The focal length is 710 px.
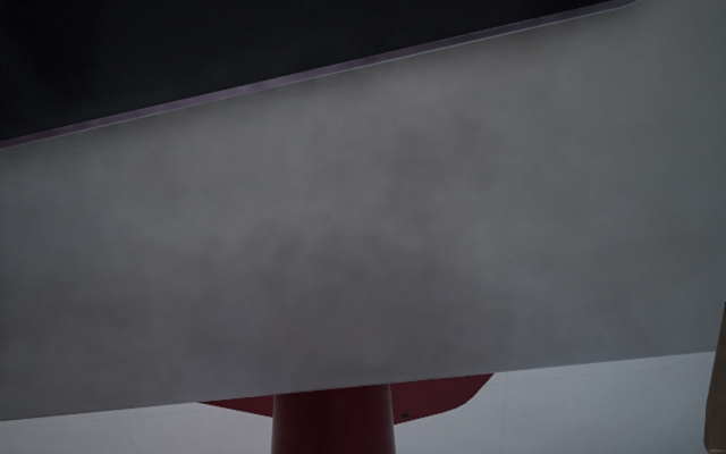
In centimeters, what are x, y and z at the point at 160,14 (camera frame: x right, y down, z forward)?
(-2.1, -2.2, 7.4)

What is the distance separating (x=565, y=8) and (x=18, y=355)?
11.1cm

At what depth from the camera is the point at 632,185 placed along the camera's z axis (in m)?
0.109

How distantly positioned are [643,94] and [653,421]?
64.77 inches

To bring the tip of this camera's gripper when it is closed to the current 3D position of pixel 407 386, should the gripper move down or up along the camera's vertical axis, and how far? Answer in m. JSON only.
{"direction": "down", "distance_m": 0.221}

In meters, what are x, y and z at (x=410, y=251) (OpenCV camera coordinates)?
(0.008, 0.004, 0.116)

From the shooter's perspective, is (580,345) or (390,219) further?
(580,345)

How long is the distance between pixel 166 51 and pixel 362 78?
28 millimetres

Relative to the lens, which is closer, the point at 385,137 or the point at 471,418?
the point at 385,137

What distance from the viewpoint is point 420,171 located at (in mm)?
105

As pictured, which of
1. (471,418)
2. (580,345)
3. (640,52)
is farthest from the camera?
(471,418)

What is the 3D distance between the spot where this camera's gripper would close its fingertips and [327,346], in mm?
67

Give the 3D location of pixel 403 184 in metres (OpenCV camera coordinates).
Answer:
(0.006, -0.006, 0.107)

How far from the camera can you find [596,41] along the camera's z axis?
0.302 ft

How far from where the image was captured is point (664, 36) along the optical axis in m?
0.092

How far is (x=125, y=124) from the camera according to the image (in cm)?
9.7

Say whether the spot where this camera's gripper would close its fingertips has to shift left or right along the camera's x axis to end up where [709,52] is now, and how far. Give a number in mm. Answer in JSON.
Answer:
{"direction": "right", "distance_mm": 50}

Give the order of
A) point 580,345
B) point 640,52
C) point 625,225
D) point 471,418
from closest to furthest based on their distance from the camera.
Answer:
point 640,52 < point 625,225 < point 580,345 < point 471,418

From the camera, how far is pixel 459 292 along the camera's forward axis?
12.4cm

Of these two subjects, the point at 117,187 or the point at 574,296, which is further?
the point at 574,296

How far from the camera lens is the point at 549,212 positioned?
112mm

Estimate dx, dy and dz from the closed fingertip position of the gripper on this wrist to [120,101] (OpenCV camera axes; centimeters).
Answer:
(-2.4, -2.6, 1.4)

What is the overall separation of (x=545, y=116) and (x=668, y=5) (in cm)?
2.1

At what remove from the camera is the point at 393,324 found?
129mm

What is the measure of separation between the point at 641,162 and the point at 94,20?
0.078m

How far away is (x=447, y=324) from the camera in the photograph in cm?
12.9

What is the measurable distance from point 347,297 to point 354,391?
2.041 feet
